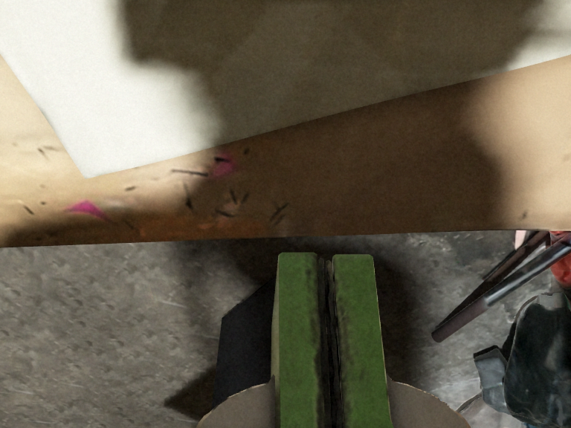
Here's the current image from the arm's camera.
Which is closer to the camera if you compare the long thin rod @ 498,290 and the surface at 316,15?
The surface at 316,15 is in front.
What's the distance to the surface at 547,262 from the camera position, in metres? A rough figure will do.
That's 0.85 m.
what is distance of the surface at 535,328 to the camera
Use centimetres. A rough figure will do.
About 96 cm from the camera.
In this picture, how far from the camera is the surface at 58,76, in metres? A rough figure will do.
The surface at 58,76 sits about 0.23 m away.
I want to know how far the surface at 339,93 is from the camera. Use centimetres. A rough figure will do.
Somewhere near 23 cm.
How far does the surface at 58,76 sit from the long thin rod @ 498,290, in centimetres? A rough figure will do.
I'd say 83 cm.
